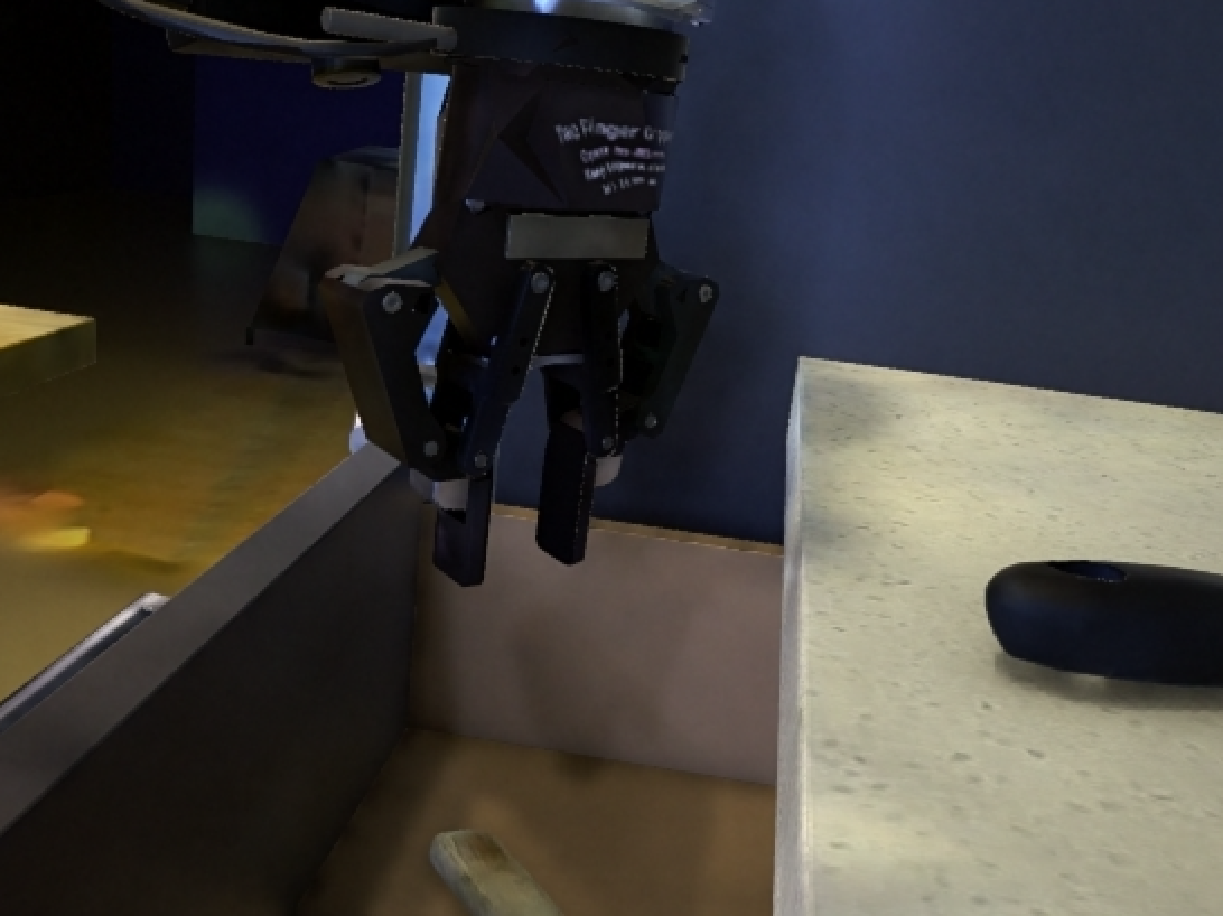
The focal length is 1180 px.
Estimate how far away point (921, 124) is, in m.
0.504
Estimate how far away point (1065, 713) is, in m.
0.233
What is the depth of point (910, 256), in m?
0.517
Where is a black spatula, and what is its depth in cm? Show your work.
Position in the image: (1083, 605)
Opposite edges: (1177, 687), (1190, 569)
Span in pixels = √((1190 − 1177)² + (687 − 569)²) = 119 px
True span ≈ 2.4 cm
Distance = focal length × true span ÷ span in pixels = 1180 × 2.4 ÷ 119 = 23.8 cm
